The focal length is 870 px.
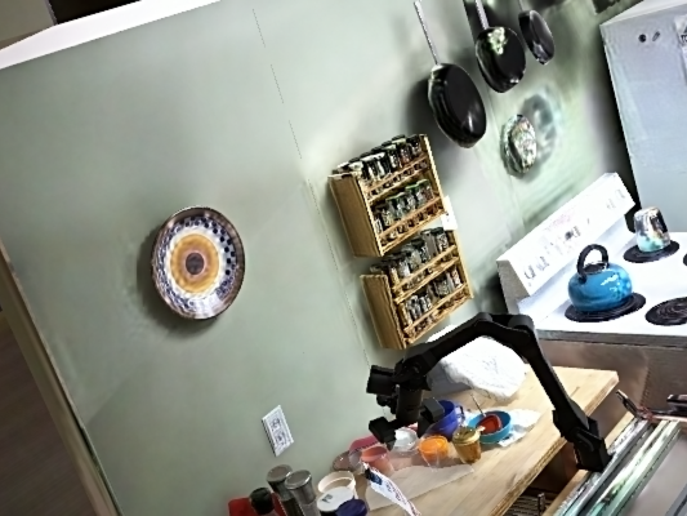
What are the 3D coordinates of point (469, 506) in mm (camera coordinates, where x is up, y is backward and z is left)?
(-572, -2006, -291)

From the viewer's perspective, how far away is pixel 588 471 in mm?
1998

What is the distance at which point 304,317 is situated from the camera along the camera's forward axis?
2.30m

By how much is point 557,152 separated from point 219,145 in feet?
5.26

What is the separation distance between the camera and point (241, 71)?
216.8cm

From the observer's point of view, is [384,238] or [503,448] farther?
[384,238]

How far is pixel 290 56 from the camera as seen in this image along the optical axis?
229.1cm

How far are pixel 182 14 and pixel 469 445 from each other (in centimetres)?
125.1

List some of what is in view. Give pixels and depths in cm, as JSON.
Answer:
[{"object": "blue kettle", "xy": [602, 297], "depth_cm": 269.4}, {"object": "hanging pan", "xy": [507, 74], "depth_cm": 268.8}]

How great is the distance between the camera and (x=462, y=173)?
2.83 m

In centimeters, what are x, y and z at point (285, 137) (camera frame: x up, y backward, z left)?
(31.6, -226.9, 15.2)

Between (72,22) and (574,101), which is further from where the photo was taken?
(574,101)

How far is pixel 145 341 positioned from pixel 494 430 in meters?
0.92

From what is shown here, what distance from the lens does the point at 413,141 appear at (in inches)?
98.14

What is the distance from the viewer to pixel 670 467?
1.98 m

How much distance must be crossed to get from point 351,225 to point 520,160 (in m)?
0.93

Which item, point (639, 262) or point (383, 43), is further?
point (639, 262)

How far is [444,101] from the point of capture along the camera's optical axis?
2.52 m
